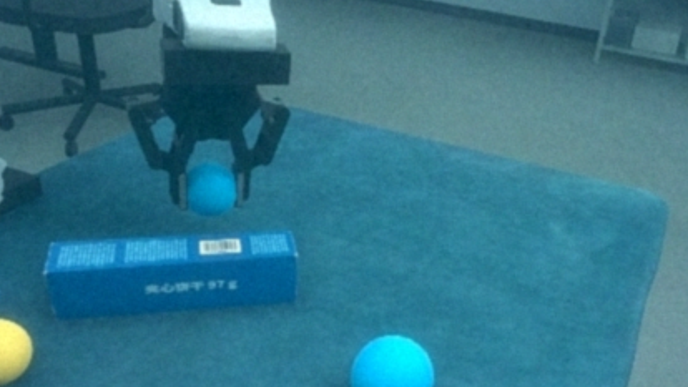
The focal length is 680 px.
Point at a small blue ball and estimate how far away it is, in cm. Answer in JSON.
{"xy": [203, 196], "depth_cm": 60.5}
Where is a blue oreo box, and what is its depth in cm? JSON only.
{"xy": [263, 261], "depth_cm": 59.6}
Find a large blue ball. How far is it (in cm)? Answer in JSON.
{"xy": [379, 372], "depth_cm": 48.4}
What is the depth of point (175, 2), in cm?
48.2
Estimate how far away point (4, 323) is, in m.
0.500
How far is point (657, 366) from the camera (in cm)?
172.9
